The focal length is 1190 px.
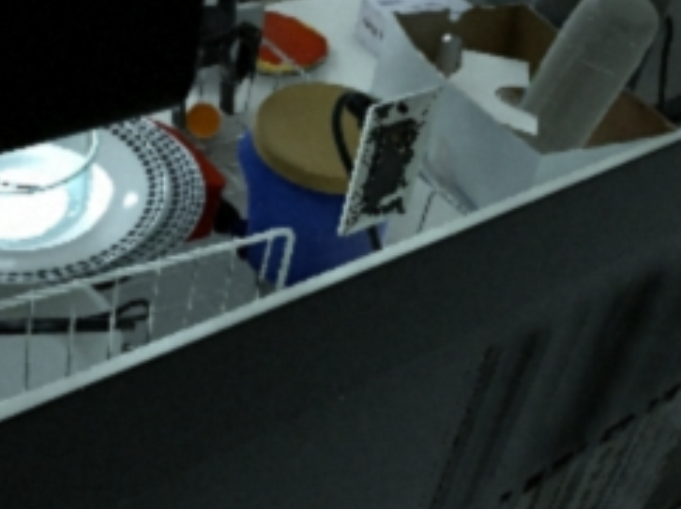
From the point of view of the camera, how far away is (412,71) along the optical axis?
141.8 cm

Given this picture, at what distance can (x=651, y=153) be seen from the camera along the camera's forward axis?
1255 millimetres

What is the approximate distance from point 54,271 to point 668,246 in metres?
0.771

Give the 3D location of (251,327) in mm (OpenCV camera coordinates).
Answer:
(-69, 57, 930)

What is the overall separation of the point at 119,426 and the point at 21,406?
99 millimetres

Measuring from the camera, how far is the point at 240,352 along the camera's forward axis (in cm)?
94.0

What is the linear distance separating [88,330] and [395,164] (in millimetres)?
296

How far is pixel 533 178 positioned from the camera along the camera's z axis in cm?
128.1

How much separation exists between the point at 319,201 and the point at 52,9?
50.0 cm

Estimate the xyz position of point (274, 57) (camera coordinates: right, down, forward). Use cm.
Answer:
(-8.6, -25.5, 153.9)

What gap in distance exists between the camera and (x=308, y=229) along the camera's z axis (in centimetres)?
110.7

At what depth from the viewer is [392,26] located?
4.778ft

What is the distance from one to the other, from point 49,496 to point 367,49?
0.920 m

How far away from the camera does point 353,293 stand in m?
1.005

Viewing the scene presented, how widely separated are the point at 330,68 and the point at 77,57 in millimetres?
935

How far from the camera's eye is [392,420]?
3.956ft

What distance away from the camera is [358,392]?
1.117 m

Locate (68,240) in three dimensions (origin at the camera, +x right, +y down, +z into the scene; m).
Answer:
(-0.242, -0.013, 1.058)
